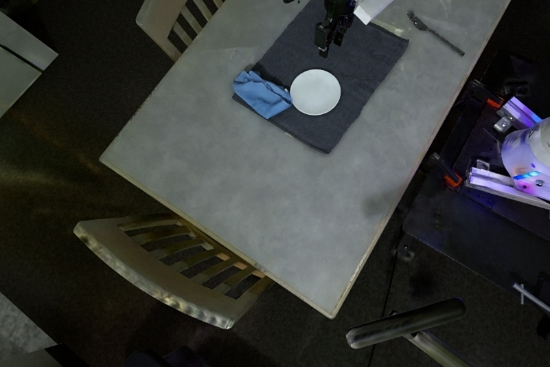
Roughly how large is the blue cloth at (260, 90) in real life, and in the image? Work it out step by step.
Actual size: about 15.9 cm
Edges: (240, 73), (283, 110)
Apparent size = sqrt((283 - 240)^2 + (110 - 73)^2) = 57 px
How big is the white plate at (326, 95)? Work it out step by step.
Actual size: about 13.9 cm
Edges: (289, 92), (340, 92)
Apparent size = 340 - 289 = 51 px
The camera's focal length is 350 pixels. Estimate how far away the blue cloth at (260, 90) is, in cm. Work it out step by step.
Depth = focal length * actual size / apparent size = 350 * 15.9 / 57 = 97.6 cm
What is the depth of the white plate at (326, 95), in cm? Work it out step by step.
Depth = focal length * actual size / apparent size = 350 * 13.9 / 51 = 95.4 cm
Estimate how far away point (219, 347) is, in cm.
149.0
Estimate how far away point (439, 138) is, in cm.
170.1
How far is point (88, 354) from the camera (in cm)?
151.2
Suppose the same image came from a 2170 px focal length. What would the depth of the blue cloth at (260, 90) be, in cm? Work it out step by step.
Depth = focal length * actual size / apparent size = 2170 * 15.9 / 57 = 605.3 cm
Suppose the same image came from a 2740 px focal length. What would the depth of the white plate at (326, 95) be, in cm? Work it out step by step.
Depth = focal length * actual size / apparent size = 2740 * 13.9 / 51 = 746.8 cm
